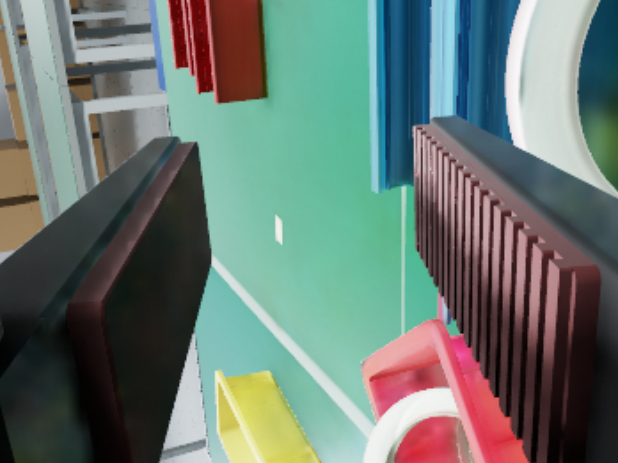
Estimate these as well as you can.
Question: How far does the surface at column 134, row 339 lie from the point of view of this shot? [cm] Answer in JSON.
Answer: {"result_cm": 6.5}

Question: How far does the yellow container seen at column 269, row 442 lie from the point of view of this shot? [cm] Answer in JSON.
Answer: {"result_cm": 65.4}

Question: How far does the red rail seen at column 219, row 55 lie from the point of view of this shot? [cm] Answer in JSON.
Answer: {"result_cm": 57.9}

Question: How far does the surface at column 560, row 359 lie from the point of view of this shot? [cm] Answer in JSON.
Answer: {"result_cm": 5.9}

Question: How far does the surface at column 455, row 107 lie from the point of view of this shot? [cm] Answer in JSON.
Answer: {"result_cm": 29.0}

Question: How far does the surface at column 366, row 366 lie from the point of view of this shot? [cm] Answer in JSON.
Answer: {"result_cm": 39.0}

